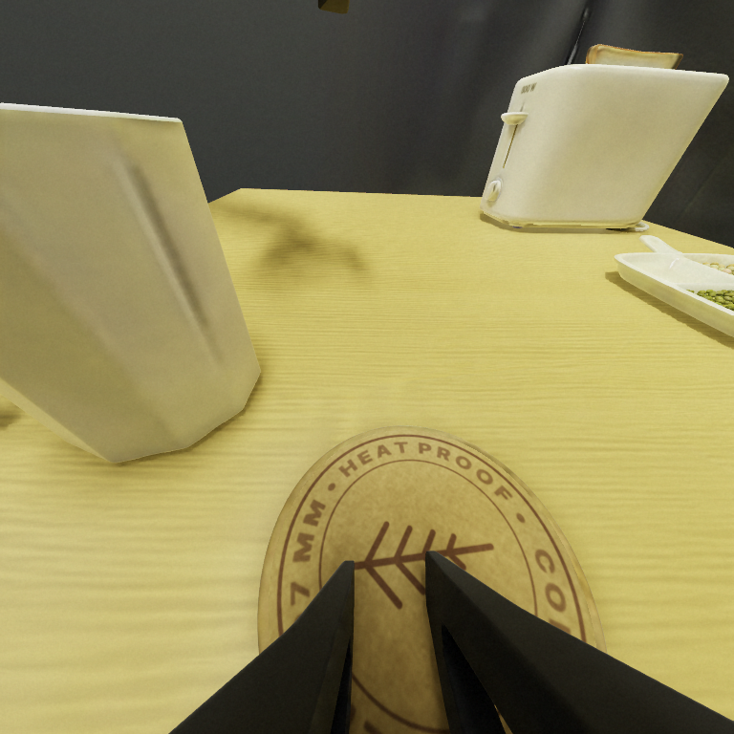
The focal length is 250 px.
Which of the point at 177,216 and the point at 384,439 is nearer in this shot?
the point at 177,216

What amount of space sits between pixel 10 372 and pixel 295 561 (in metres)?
0.094

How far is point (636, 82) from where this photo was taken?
0.284m

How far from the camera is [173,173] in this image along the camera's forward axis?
0.072 m

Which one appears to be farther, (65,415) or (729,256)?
(729,256)

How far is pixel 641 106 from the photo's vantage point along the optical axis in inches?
11.71

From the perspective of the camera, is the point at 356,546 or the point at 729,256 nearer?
the point at 356,546

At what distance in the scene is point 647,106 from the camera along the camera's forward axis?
298mm

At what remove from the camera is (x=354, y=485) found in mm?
94

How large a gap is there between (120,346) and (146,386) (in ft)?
0.053

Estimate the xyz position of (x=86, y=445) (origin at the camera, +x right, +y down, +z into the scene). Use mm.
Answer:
(-103, 29, 93)

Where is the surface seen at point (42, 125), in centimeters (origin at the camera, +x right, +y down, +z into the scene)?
(-6.2, -4.6, 4.9)

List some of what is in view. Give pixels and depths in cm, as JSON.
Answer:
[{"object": "white sectioned dish", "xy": [666, 277], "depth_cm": 26.1}, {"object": "cream toaster", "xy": [617, 130], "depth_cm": 31.0}]

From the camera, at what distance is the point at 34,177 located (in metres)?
0.050

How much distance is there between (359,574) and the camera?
75mm

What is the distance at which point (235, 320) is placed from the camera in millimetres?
110

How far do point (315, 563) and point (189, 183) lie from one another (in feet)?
0.402

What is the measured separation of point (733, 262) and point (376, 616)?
0.471 meters
